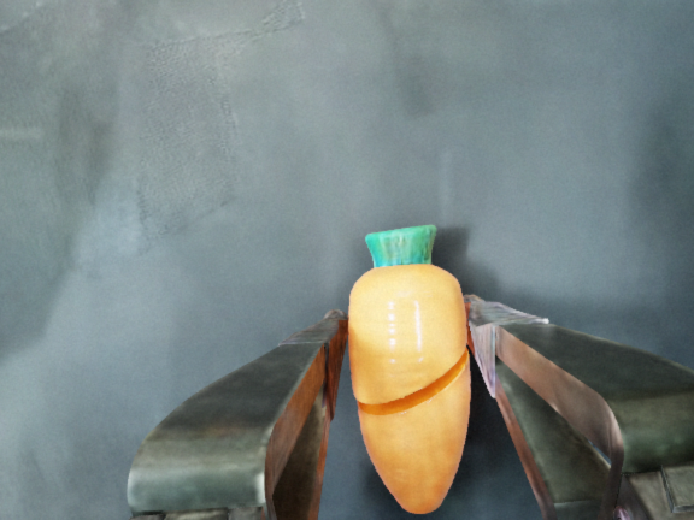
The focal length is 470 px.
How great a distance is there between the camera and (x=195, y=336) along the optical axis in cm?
16.3

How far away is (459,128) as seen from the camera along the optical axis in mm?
155

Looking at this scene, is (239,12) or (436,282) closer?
(436,282)

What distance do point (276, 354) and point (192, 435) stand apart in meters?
0.038

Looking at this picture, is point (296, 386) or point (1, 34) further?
point (1, 34)

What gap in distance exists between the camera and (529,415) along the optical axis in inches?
4.40

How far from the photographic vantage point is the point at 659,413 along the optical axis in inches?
2.67

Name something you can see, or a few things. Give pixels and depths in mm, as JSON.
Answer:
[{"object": "orange carrot", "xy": [412, 332], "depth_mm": 119}]

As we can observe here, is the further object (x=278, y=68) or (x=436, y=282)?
(x=278, y=68)

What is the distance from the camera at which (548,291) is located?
155 mm

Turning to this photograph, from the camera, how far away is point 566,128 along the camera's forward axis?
153 millimetres

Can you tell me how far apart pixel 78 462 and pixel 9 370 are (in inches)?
1.54

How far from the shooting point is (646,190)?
0.499 ft

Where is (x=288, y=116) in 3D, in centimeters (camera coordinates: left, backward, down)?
(1.9, -15.8, -4.8)

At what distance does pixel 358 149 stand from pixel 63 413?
0.133 meters

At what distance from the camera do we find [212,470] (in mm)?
71

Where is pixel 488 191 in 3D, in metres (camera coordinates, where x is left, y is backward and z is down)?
(-0.048, -0.155, -0.023)

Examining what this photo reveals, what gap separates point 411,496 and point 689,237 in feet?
0.408
